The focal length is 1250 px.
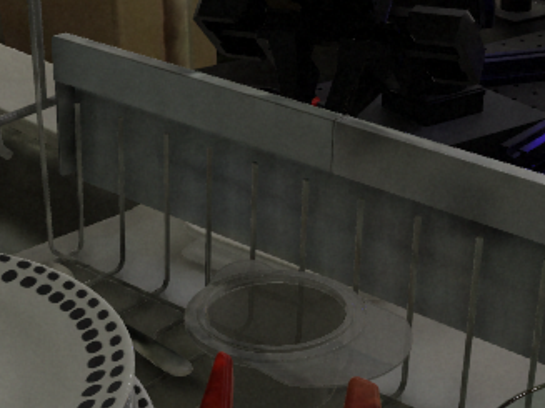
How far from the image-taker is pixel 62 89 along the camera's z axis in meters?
0.78

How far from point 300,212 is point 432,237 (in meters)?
0.09

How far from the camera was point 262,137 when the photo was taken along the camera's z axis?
67.4 cm

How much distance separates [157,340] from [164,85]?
145 millimetres

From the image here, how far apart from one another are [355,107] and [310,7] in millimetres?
72

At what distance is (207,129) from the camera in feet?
2.30

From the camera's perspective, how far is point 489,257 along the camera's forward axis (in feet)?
2.02

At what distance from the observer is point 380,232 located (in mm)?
657

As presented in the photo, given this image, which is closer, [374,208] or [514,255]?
[514,255]

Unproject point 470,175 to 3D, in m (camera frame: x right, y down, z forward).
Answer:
(0.093, -0.013, 0.590)

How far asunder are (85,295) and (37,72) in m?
0.20

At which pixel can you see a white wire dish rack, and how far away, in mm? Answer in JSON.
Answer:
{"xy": [175, 149], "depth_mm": 744}

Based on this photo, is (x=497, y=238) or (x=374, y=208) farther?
(x=374, y=208)

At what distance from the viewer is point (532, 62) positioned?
1173mm

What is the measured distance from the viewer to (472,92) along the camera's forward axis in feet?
3.39

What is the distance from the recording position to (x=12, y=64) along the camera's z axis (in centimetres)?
115.9

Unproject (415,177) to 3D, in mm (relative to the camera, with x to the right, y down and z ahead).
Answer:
(70, -13, 612)
